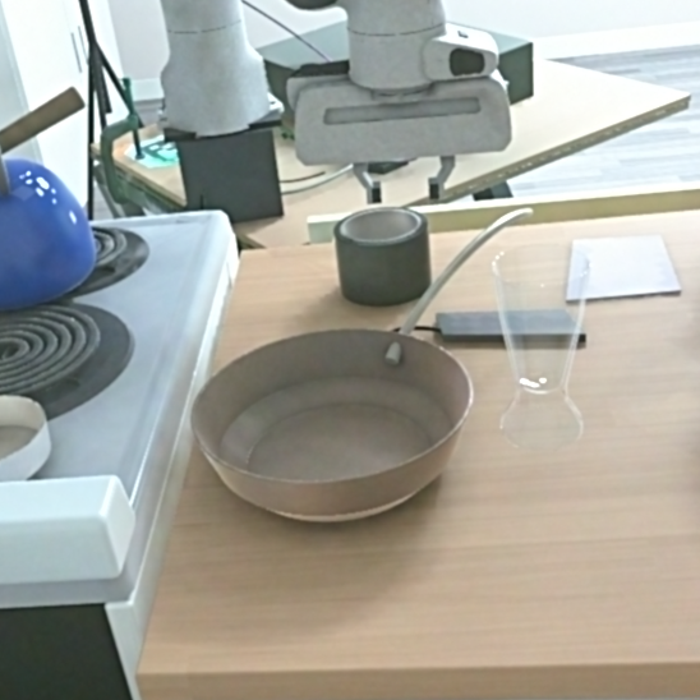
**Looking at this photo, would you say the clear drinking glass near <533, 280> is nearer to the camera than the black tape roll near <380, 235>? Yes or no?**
yes

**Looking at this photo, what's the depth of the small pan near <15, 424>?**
83.3 centimeters

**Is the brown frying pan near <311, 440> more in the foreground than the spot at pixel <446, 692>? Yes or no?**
no

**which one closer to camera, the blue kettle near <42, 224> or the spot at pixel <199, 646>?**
the spot at pixel <199, 646>

